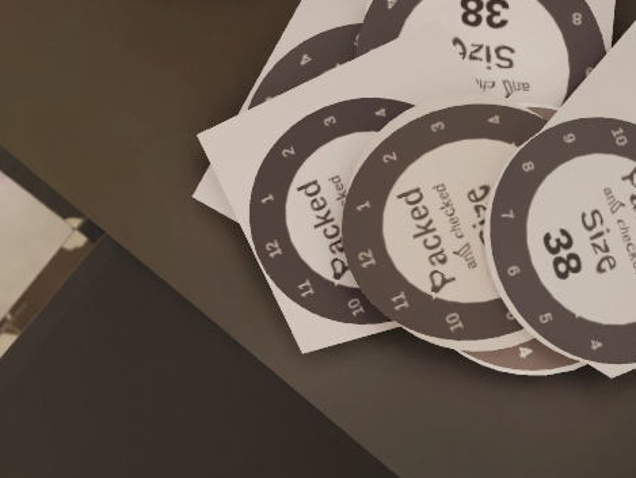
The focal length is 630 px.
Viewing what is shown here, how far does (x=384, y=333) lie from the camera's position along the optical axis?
0.13 m

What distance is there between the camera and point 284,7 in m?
0.14

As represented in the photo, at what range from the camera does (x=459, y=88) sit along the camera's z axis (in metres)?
0.13

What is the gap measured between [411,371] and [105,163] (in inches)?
3.04

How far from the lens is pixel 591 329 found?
123 mm

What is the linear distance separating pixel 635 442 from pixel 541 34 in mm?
85

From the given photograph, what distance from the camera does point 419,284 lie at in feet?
0.40

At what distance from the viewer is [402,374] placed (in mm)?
127

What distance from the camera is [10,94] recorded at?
0.14 m

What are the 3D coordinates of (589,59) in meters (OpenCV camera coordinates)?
(0.057, -0.038, 0.135)

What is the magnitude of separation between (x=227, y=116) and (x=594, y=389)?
0.09 meters

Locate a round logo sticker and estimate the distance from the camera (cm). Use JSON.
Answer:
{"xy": [384, 238], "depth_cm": 12.4}

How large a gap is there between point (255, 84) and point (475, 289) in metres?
0.06

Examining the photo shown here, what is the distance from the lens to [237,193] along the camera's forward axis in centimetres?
12.8

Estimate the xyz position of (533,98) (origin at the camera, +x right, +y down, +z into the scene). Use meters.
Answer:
(0.045, -0.029, 0.133)
